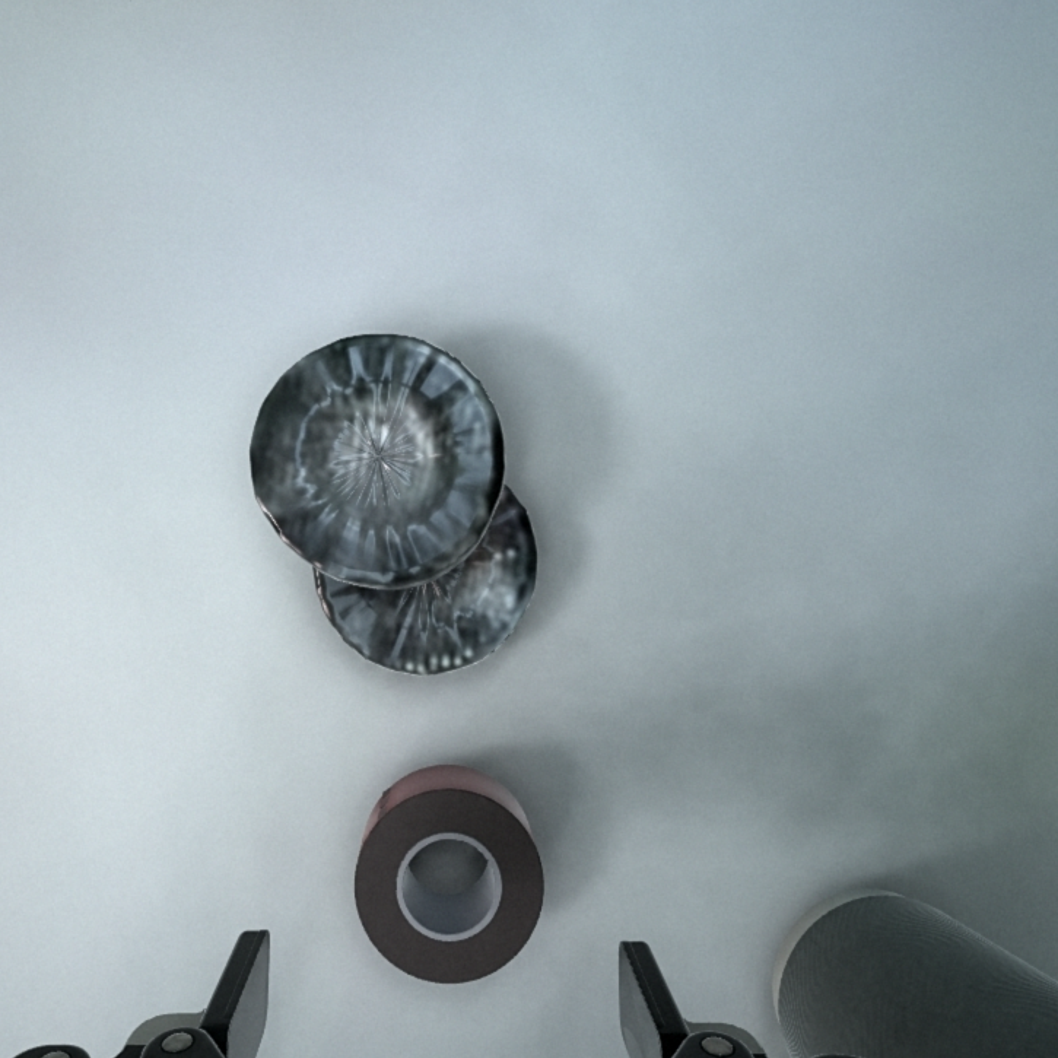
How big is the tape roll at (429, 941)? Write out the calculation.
Physical size ~ 5.2 cm
Edges: (354, 874), (542, 874)
Size in pixels = 542 - 354 = 188 px
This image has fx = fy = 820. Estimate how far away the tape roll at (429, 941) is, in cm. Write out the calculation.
Depth = focal length * physical size / size in pixels = 820 * 5.2 / 188 = 22.7 cm
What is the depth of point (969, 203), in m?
0.266
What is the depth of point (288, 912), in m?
0.254
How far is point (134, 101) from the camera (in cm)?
26.8
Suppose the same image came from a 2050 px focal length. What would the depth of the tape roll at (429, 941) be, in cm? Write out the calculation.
Depth = focal length * physical size / size in pixels = 2050 * 5.2 / 188 = 56.7 cm
